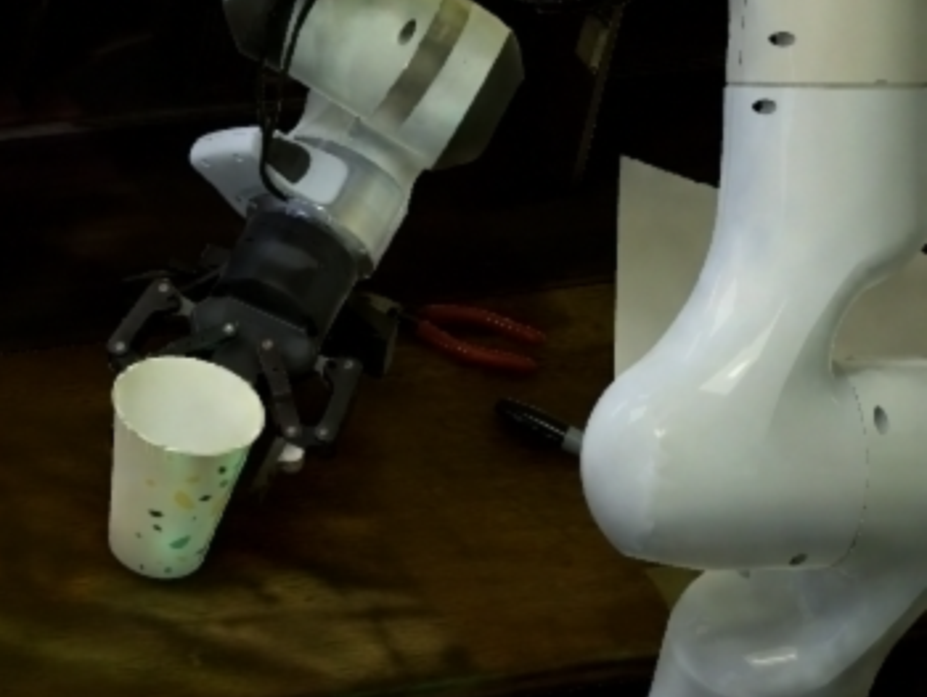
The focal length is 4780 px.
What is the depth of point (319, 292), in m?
2.875
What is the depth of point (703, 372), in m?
2.413
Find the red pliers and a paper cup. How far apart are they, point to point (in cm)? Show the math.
Red pliers: pixel (414, 321), depth ≈ 305.7 cm
Paper cup: pixel (186, 483), depth ≈ 278.2 cm
Offset in the image plane ≈ 18.0 cm
Depth offset = 305.7 - 278.2 = 27.5 cm
Distance = √(offset in the image plane² + depth offset²) = √(18.0² + 27.5²) = 32.9 cm
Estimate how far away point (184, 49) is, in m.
3.235
